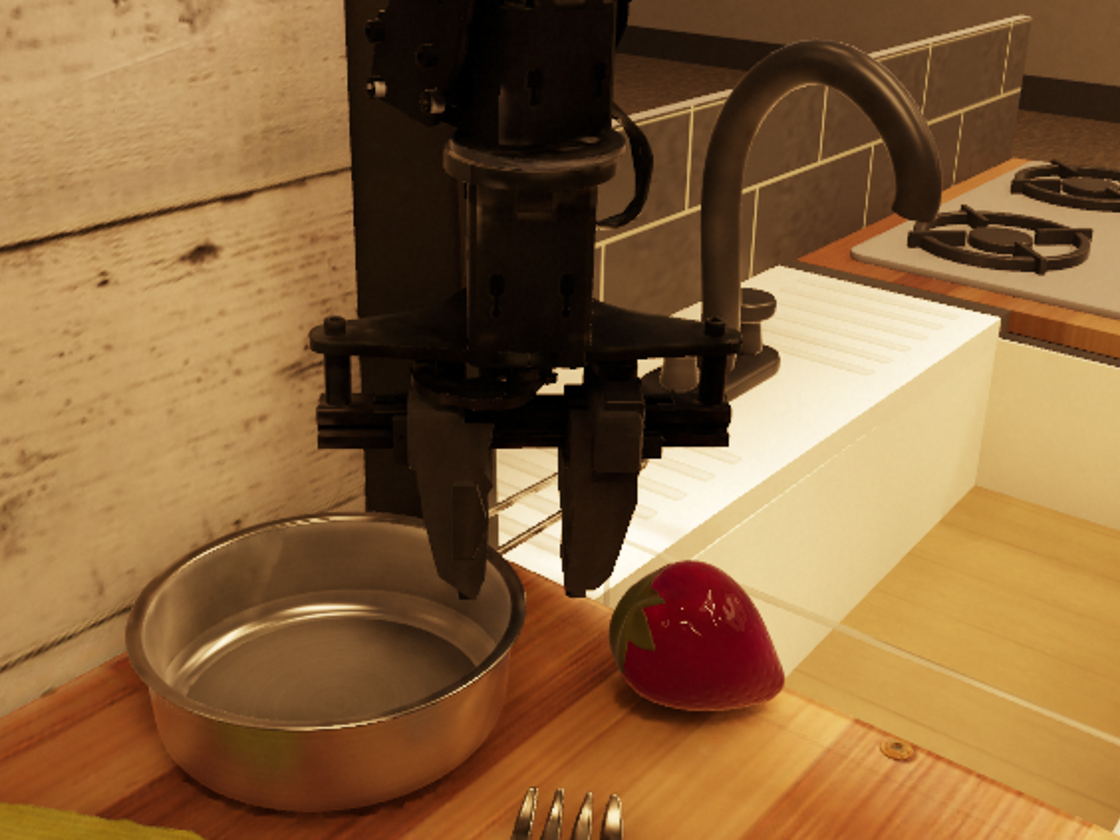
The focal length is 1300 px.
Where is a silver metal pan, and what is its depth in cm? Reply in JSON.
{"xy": [340, 660], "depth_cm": 35.4}
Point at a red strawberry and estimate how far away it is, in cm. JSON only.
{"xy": [701, 658], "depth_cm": 31.4}
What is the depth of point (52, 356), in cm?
31.7
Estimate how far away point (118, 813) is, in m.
0.300
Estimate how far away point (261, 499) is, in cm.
38.6
